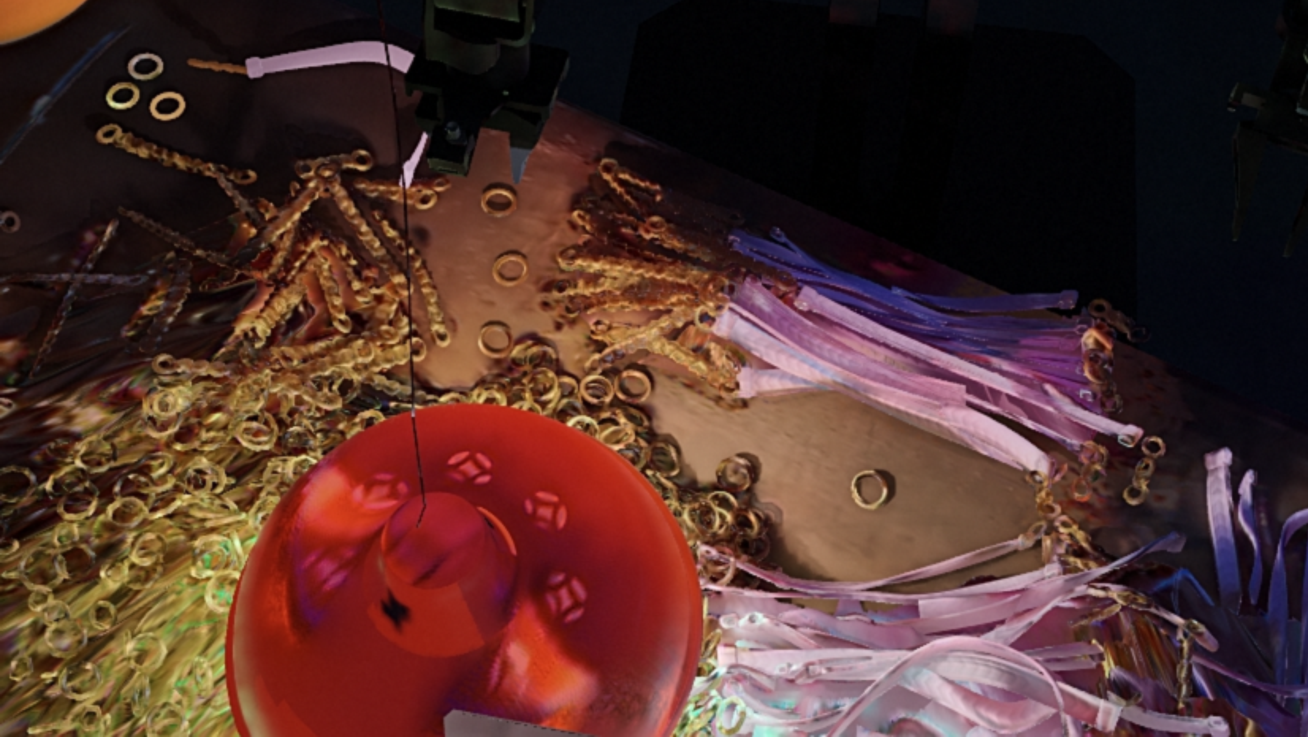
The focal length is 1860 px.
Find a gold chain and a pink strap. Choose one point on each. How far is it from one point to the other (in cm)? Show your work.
Gold chain: at (148, 149), depth ≈ 153.3 cm
Pink strap: at (1009, 671), depth ≈ 123.5 cm
Gap in the image plane ≈ 76.9 cm
Depth gap = 153.3 - 123.5 = 29.8 cm
Distance = sqrt(gap in the image plane^2 + depth gap^2) = sqrt(76.9^2 + 29.8^2) = 82.5 cm
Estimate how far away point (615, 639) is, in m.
1.033
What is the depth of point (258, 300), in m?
1.437
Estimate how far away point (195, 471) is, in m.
1.297
